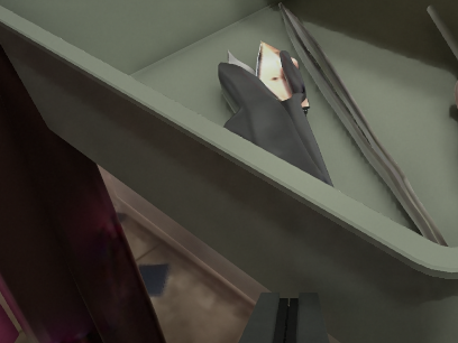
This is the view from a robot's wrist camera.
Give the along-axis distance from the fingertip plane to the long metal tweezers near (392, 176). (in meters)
0.050
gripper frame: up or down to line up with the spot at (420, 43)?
up
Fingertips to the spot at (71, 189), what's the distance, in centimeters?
17.7
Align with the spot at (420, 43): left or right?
right
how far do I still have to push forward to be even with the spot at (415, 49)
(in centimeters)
13.3
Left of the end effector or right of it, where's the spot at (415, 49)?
right
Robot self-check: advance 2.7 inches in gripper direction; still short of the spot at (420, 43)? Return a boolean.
True
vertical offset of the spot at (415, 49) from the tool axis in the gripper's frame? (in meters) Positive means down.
-0.076
